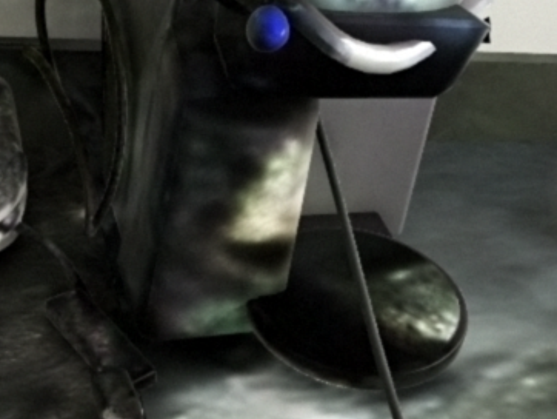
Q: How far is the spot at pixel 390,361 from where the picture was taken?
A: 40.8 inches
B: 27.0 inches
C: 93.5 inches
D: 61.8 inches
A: B
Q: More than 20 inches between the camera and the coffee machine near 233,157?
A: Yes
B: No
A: A
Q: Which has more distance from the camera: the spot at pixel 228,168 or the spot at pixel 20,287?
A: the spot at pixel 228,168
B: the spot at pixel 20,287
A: B
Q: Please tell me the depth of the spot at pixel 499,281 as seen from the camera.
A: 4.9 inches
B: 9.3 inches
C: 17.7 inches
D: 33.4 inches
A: D
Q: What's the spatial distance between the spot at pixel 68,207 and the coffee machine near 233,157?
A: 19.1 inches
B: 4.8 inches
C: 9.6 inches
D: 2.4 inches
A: C
